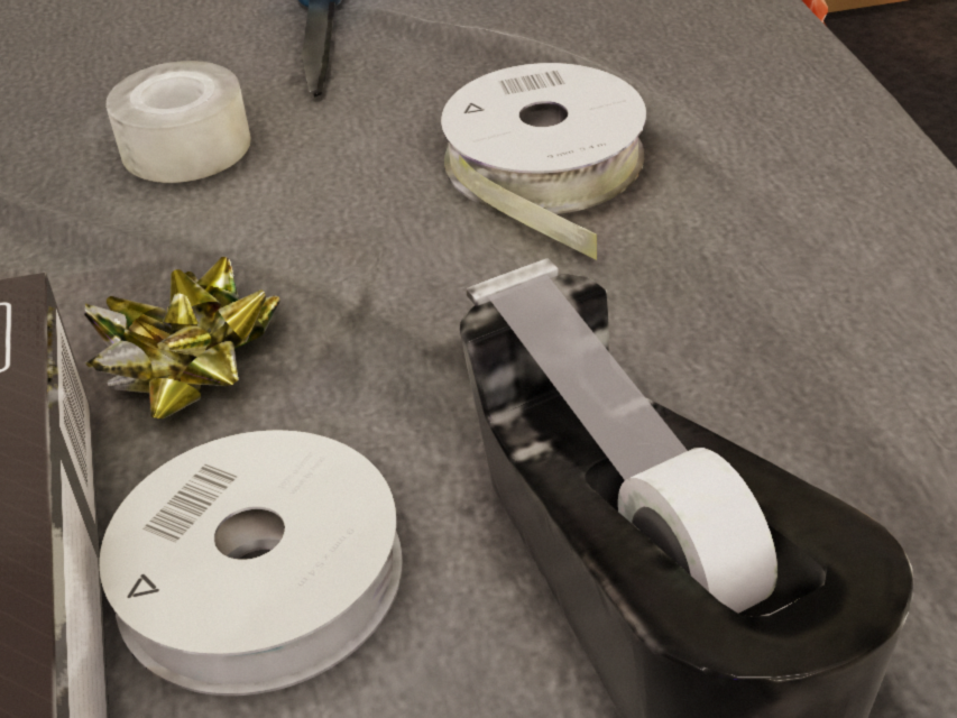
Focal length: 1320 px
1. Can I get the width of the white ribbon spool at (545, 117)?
8.4 centimetres
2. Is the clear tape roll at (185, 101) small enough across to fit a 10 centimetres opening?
yes
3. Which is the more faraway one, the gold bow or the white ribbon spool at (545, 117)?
the white ribbon spool
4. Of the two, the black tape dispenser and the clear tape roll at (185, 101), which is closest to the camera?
the black tape dispenser
